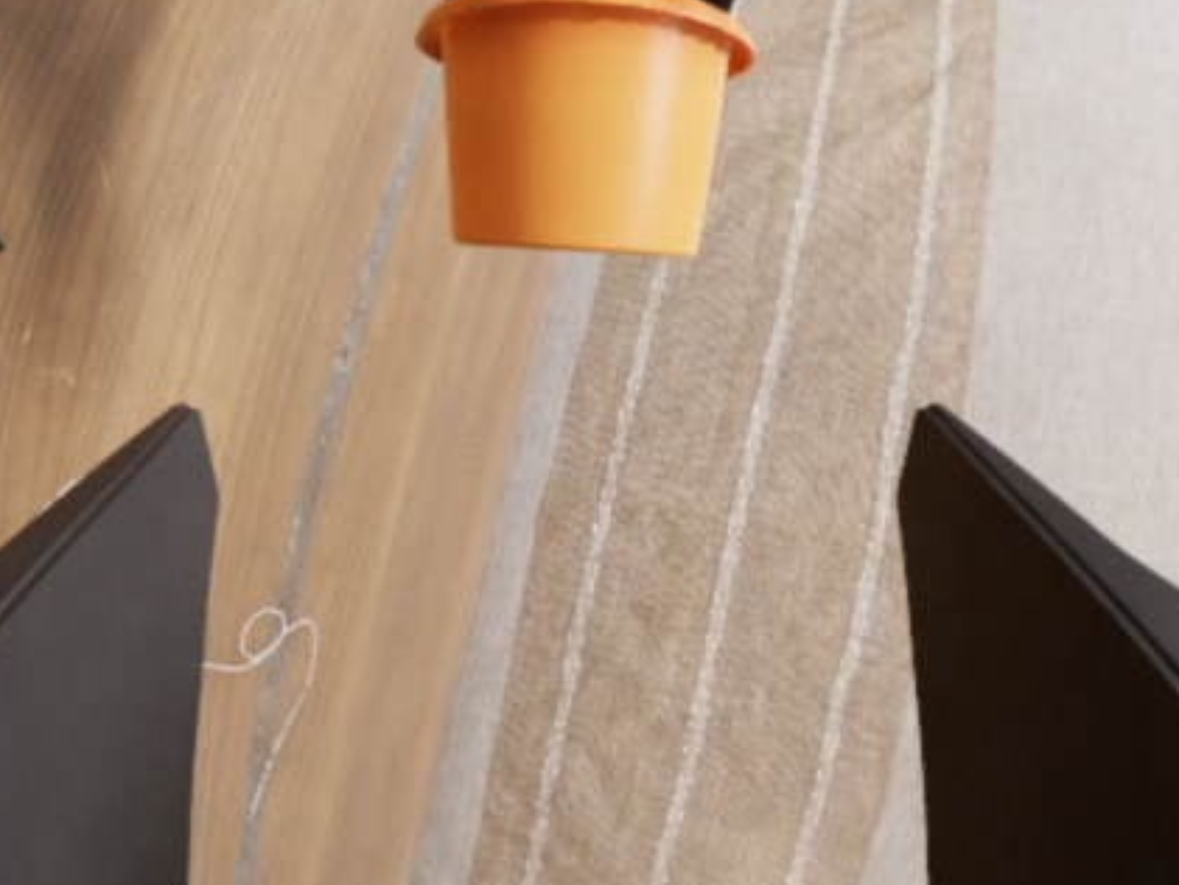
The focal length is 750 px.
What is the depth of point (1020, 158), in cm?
56.1
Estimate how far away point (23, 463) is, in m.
0.214
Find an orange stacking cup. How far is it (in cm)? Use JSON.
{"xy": [625, 91], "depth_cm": 10.7}
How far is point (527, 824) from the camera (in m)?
0.554
